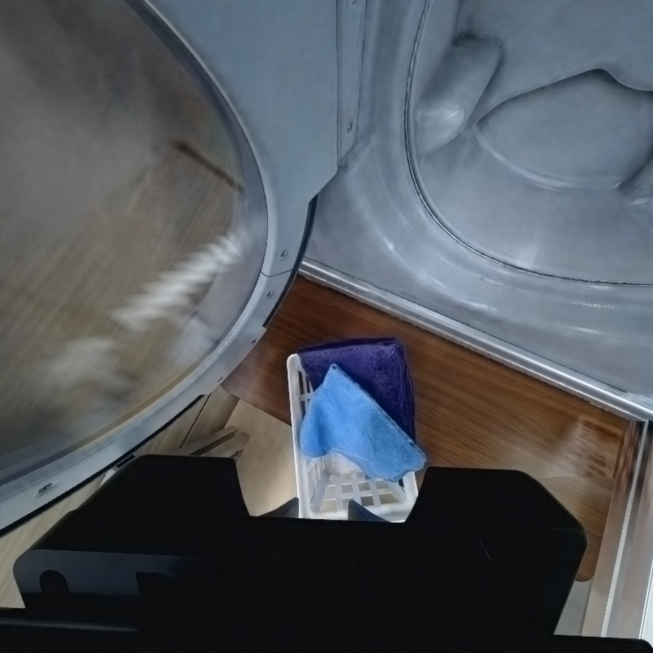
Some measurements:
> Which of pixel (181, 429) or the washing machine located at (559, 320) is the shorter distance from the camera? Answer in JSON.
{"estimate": "washing machine located at (559, 320)"}
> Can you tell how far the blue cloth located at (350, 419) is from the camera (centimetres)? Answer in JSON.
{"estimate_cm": 20.5}
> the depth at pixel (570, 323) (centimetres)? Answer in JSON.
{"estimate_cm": 18.6}
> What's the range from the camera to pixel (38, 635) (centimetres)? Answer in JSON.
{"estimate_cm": 2.6}
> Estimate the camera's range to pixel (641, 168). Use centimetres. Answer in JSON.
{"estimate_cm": 17.4}
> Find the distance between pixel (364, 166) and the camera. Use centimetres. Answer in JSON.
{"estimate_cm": 14.4}
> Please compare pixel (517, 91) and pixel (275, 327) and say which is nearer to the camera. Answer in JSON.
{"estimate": "pixel (517, 91)"}
